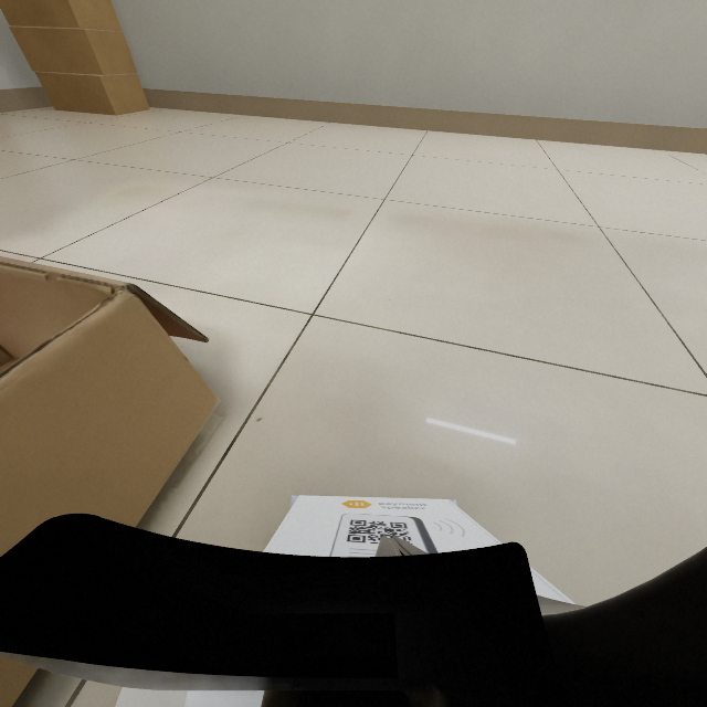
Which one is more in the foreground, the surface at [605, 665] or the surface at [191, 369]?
surface at [605, 665]

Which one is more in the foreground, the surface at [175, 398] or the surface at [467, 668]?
surface at [467, 668]

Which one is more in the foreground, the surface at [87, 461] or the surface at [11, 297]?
surface at [87, 461]

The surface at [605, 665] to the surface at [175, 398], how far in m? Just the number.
0.327

